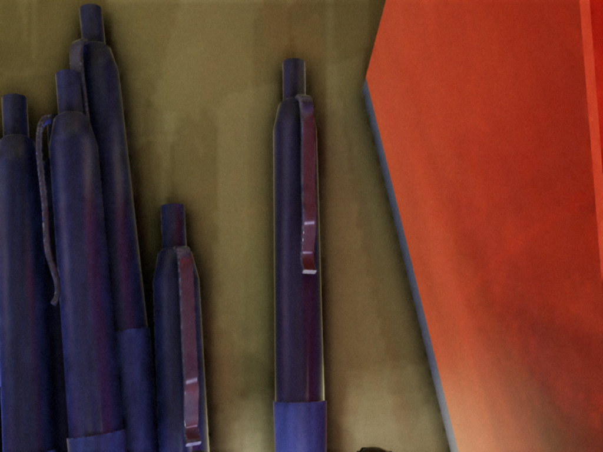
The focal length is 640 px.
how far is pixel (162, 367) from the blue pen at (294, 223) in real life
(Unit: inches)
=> Straight line: 1.8 in.
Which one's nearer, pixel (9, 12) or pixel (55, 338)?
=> The nearer one is pixel (55, 338).
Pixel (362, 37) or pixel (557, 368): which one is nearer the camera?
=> Pixel (557, 368) is the nearer one.
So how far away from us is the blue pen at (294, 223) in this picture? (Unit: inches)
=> The camera is 6.1 in from the blue pen at (294, 223).
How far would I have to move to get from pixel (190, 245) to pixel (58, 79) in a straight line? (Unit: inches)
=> About 2.1 in.
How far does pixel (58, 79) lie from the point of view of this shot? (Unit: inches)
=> Estimated at 6.2 in.
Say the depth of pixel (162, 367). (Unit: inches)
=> It's roughly 5.9 in from the lens.
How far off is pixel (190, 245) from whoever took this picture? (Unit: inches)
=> 6.5 in.
